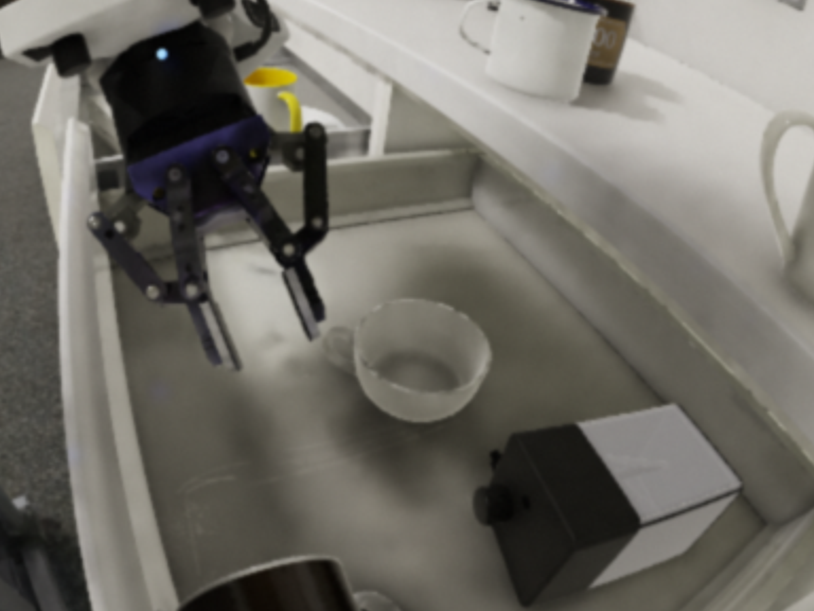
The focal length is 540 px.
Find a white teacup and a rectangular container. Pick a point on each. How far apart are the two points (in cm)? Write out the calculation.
White teacup: pixel (429, 359), depth ≈ 43.2 cm
Rectangular container: pixel (689, 469), depth ≈ 27.9 cm
Gap in the image plane ≈ 15.7 cm
Depth gap = 43.2 - 27.9 = 15.3 cm
Total distance = √(gap in the image plane² + depth gap²) = √(15.7² + 15.3²) = 21.9 cm
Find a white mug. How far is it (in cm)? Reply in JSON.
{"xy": [547, 51], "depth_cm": 36.2}
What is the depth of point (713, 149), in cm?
38.1
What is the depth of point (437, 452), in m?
0.38
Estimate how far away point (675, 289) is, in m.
0.26
